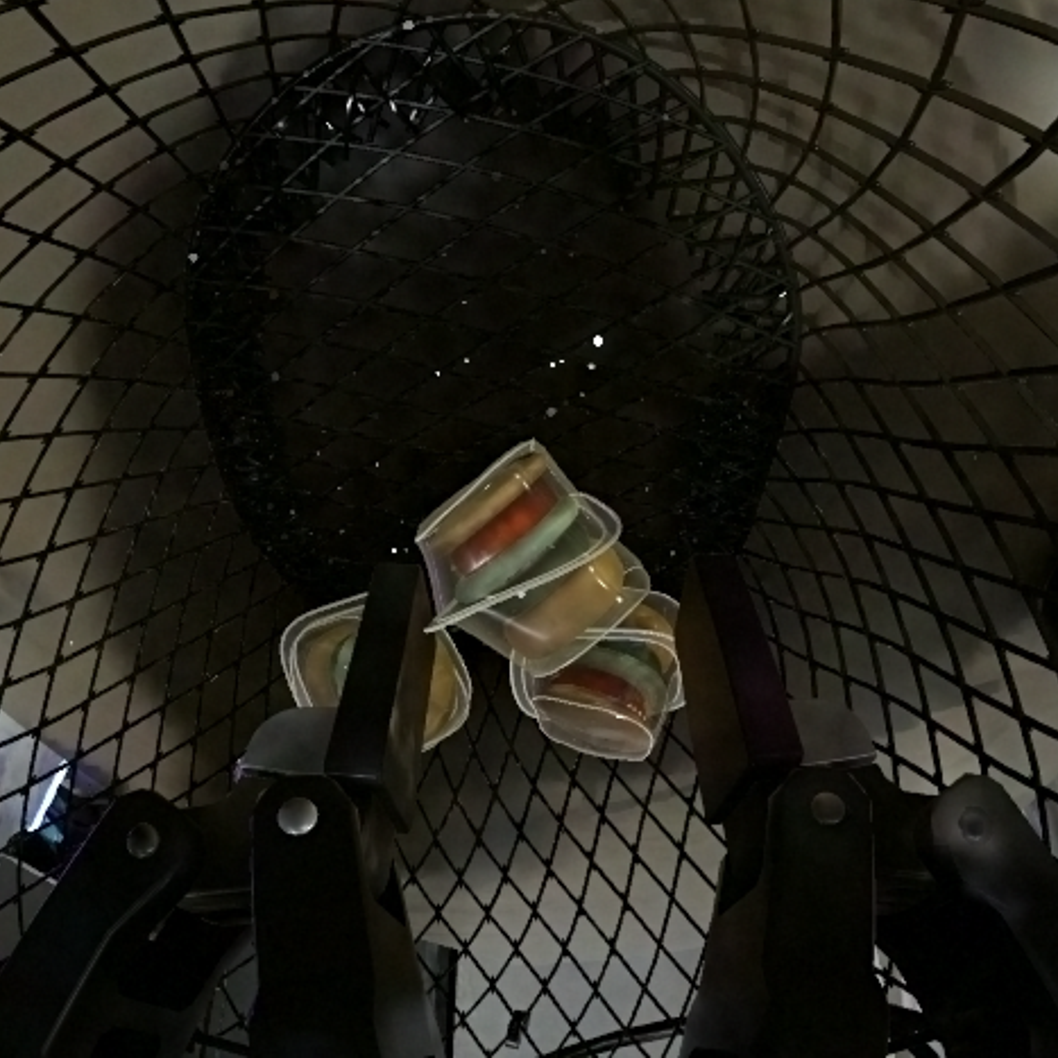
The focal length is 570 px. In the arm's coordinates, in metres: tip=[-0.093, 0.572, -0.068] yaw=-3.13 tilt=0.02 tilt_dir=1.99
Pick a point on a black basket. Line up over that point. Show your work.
Black basket: at (642, 66)
Going straight down, the gripper lands at: (555, 535)
Gap right in the image ≈ 0.011 m
Gap up in the image ≈ 0.079 m
Image right, in the arm's axes = (cos(yaw), sin(yaw)) = (cos(-3.13), sin(-3.13)) = (-1.000, -0.012)
Image up, in the arm's axes = (-sin(yaw), cos(yaw)) = (0.012, -1.000)
Move = gap right × image right + gap up × image up = 0.011 × (-1.000, -0.012) + 0.079 × (0.012, -1.000) = (-0.010, -0.079) m
New position = tip + move = (-0.093, 0.572) + (-0.010, -0.079) = (-0.103, 0.493) m
Distance to move = √((-0.010)² + (-0.079)²) = 0.080 m
Lined up before moving (within 0.02 m)? 0.080 ≥ 0.02, so no
